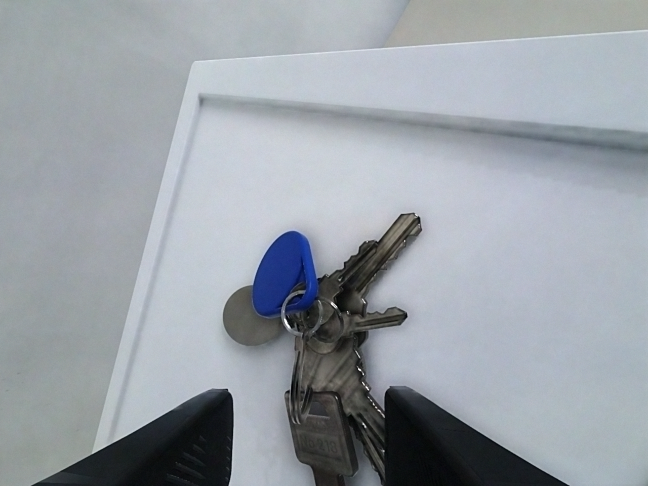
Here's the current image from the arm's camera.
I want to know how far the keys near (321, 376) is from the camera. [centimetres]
Its depth is about 8.5 centimetres.

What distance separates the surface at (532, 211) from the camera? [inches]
It's roughly 2.5 inches from the lens.

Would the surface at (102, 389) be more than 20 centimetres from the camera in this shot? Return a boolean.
True

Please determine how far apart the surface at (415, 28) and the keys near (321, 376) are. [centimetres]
Just about 41.0 centimetres.

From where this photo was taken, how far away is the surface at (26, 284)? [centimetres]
The camera is 28.4 centimetres from the surface at (26, 284).

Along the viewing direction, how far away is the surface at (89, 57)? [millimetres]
The surface at (89, 57) sits about 214 millimetres away.

